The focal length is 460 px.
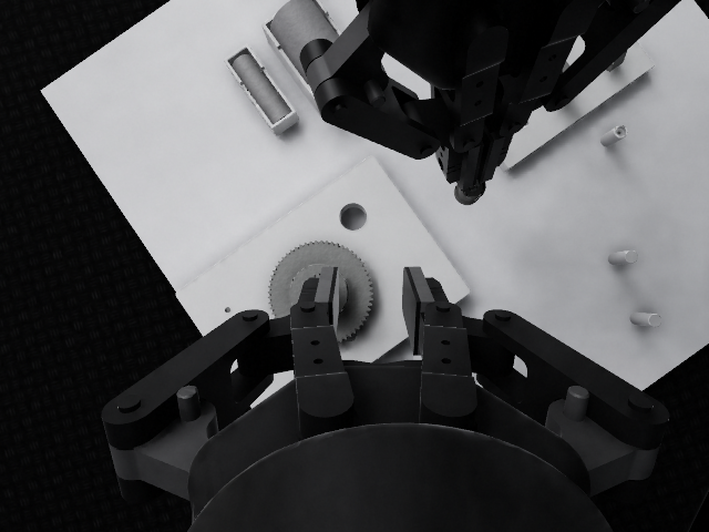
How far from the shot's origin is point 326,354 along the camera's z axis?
11.9cm

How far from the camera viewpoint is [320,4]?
0.923 ft

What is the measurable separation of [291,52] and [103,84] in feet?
0.43

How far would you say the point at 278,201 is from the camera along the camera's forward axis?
0.30 m

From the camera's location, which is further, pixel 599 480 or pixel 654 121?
pixel 654 121

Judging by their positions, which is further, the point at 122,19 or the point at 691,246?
the point at 122,19

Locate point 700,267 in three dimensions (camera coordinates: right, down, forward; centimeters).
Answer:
(21.8, 0.1, 28.8)

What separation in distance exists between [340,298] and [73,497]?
0.726 feet

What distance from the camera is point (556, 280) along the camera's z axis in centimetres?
28.9

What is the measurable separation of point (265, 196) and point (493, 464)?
10.20 inches

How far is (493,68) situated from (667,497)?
297mm

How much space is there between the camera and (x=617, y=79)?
0.29 m

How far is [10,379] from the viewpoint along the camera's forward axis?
11.85 inches

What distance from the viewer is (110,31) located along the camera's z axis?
31.2cm

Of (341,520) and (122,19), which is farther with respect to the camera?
(122,19)

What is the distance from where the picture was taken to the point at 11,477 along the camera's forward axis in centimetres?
29.7

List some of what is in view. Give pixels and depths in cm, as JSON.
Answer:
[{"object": "thin grey cylinder", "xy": [245, 71], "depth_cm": 28.8}]

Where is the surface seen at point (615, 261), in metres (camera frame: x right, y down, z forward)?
(0.161, -0.003, 0.282)
